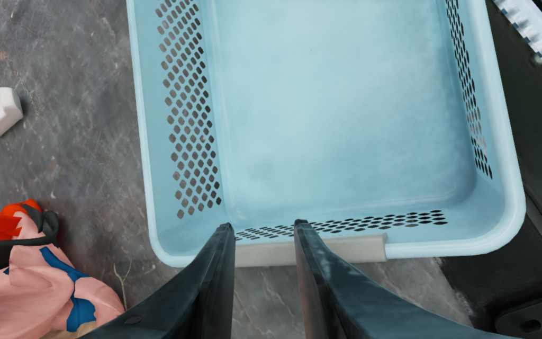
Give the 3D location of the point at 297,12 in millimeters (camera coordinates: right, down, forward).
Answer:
(22, -130, 284)

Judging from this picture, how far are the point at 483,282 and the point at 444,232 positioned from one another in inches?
3.43

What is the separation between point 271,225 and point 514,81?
195 mm

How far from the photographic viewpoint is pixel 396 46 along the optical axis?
246mm

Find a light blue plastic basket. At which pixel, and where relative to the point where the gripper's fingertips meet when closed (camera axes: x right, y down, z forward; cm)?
[317,130], offset (4.0, -5.0, 13.3)

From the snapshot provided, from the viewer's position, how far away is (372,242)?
0.17 m

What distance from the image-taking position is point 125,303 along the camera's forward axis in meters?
0.09

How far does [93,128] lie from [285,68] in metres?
0.25

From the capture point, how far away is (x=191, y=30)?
340 millimetres

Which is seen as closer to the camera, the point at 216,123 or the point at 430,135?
the point at 430,135

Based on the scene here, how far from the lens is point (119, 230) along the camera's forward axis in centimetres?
37.3

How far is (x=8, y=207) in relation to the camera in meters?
0.41

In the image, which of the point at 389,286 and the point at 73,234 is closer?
the point at 389,286

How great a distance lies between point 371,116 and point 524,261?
133 millimetres

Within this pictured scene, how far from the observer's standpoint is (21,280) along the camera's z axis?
0.32 metres

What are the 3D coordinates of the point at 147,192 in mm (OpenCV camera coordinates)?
(-86, 16, 238)

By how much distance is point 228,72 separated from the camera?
31.5 cm

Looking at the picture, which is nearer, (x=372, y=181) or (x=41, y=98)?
(x=372, y=181)
